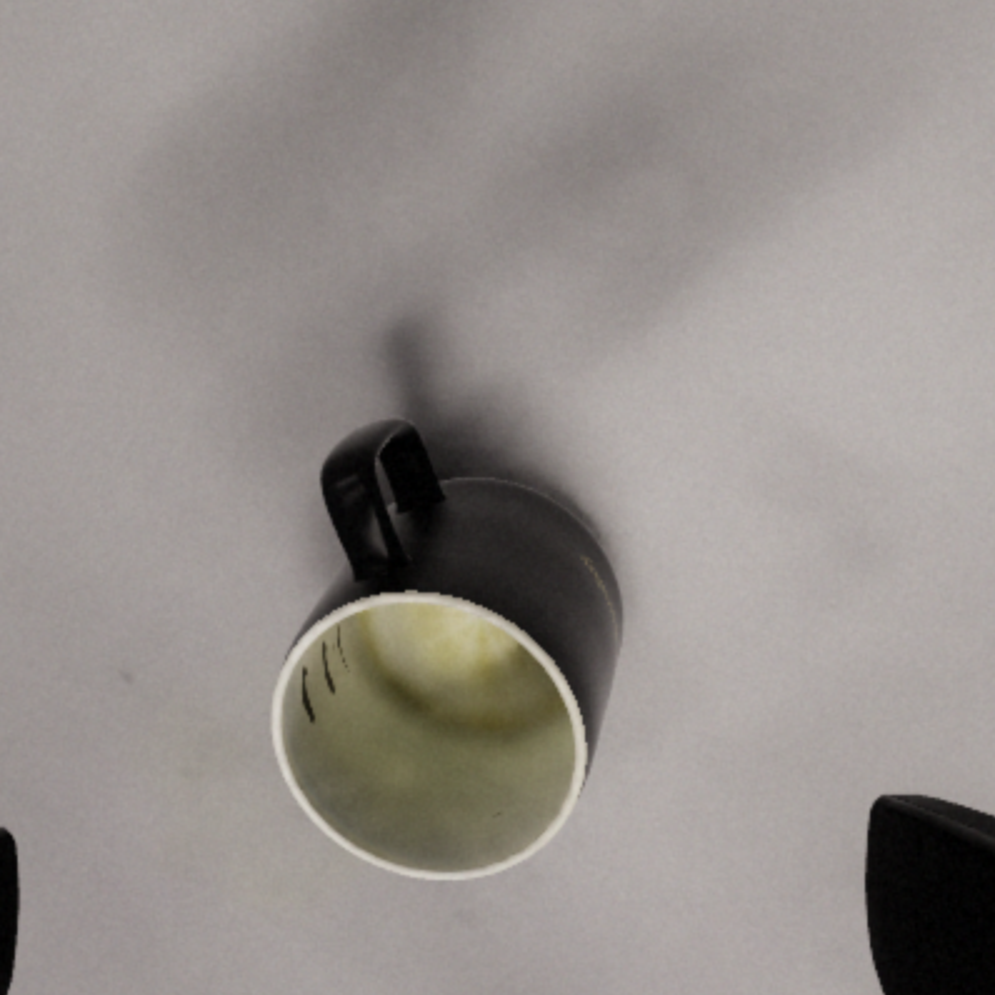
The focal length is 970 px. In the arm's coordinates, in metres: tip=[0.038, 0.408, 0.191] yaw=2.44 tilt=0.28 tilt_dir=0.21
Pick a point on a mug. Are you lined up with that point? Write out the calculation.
Mug: pixel (383, 743)
Spot straight below the gripper: (581, 463)
Offset right in the picture ≈ -0.058 m
Offset up in the picture ≈ -0.085 m
Picture right, in the arm's axes = (cos(yaw), sin(yaw)) = (cos(2.44), sin(2.44)) = (-0.764, 0.645)
Picture up, in the arm's axes = (-sin(yaw), cos(yaw)) = (-0.645, -0.764)
Move = offset right * picture right + offset up * picture up = -0.058 * (-0.764, 0.645) + (-0.085) * (-0.645, -0.764) = (0.099, 0.028) m
Goal = tip + move = (0.038, 0.408) + (0.099, 0.028) = (0.137, 0.436) m
Length of the move = sqrt(0.099^2 + 0.028^2) = 0.103 m
Lined up (within 0.02 m)? 0.103 >= 0.02, so no
